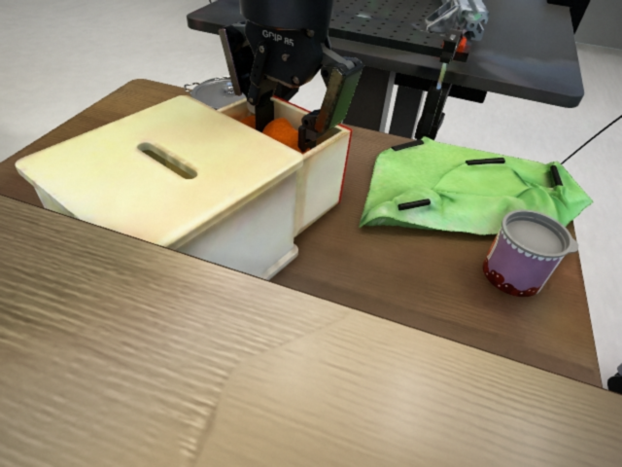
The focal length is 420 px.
(1) Can you tell me whether the spot at pixel [438, 231] or the can seen at [540, 243] is closer to the camera?
Solution: the can seen at [540, 243]
(2) Say the depth of the spot at pixel [469, 338]. (Unit: centimeters)
Solution: about 34.8 cm
(3) Which has the larger distance to the camera, the spot at pixel [416, 219] or the spot at pixel [388, 392]?
Solution: the spot at pixel [416, 219]
(4) Would the spot at pixel [121, 359] be farther from the viewpoint than the green cloth seen at [440, 196]? True or false?
Solution: false
(5) How far off is the spot at pixel [49, 281] from whoever took this picture (centimeters)?
Solution: about 20.5 cm
